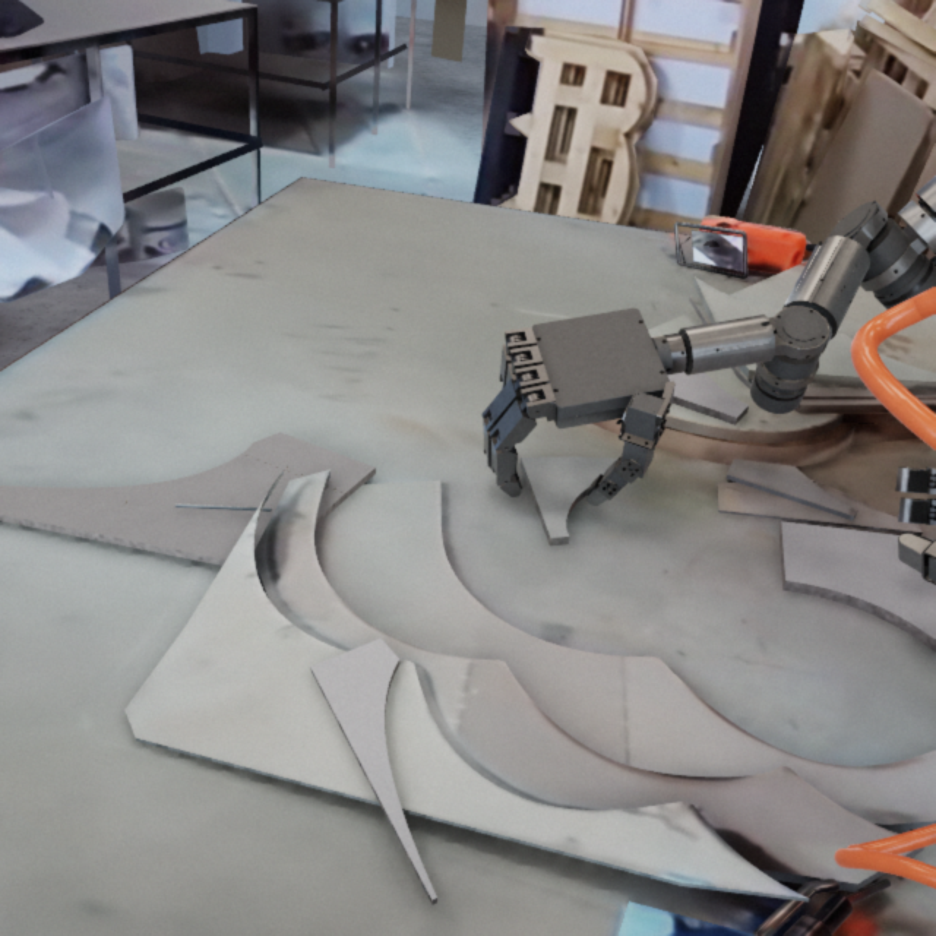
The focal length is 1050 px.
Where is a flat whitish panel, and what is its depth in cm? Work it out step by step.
Location: (223, 667)
Edge pixels: (124, 710), (320, 642)
Apparent span = sqrt((320 - 124)**2 + (710 - 642)**2) = 207 px
Physical span ~ 16.3 cm
Depth = focal length * physical span / apparent span = 1050 * 16.3 / 207 = 82.7 cm
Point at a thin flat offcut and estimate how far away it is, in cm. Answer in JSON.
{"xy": [746, 500], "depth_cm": 119.5}
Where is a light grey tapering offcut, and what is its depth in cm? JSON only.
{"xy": [357, 669], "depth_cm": 84.9}
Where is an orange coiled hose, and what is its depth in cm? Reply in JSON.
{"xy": [894, 321], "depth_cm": 45.8}
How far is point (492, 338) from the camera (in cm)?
155.6
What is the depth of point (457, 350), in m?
1.508
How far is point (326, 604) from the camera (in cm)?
93.5
